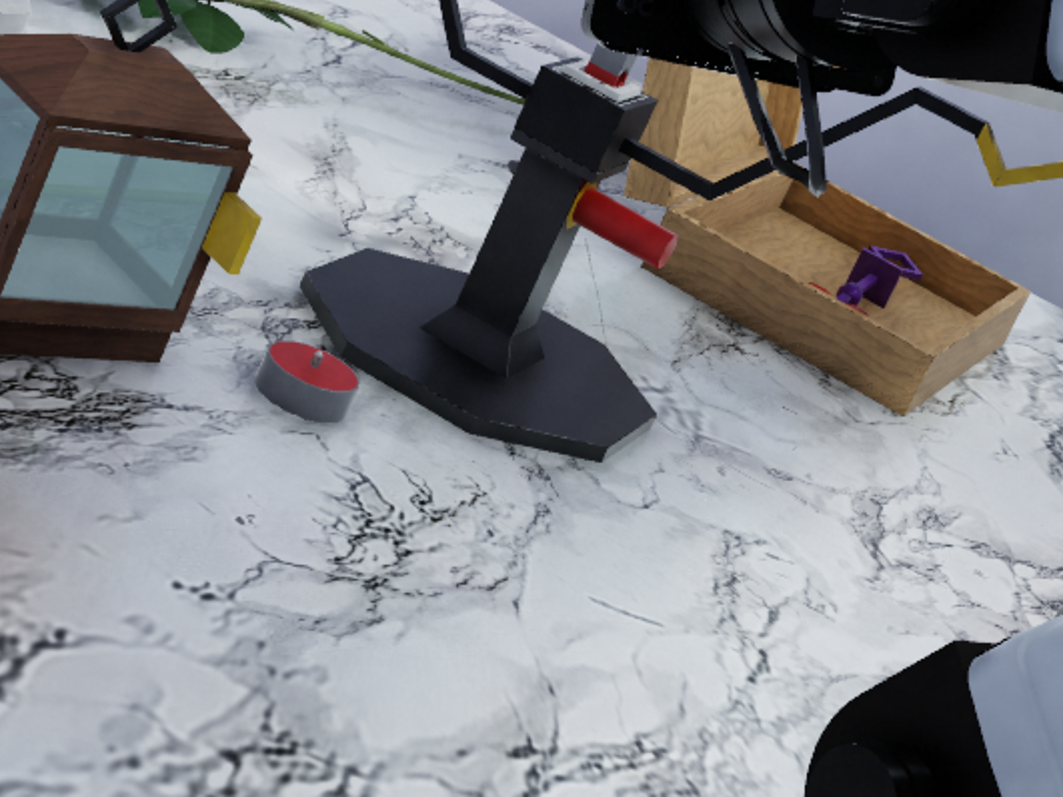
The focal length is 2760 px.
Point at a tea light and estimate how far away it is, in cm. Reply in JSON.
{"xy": [307, 381], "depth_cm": 104.4}
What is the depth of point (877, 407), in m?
1.328
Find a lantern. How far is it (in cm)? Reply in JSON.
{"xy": [35, 173], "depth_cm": 95.5}
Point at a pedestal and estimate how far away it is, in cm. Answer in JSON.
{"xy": [475, 377], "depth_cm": 113.2}
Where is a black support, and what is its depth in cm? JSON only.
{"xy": [579, 137], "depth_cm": 111.9}
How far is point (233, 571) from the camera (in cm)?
91.3
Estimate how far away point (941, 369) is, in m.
1.357
